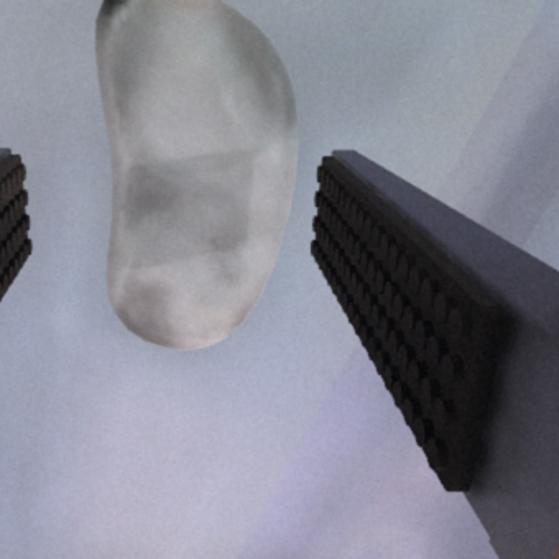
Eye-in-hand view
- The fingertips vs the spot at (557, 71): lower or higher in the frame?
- lower
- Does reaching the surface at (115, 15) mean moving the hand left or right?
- left
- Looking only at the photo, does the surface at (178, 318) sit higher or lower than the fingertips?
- lower
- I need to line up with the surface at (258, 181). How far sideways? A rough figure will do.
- right: 2 cm
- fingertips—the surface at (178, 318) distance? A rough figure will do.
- 4 cm
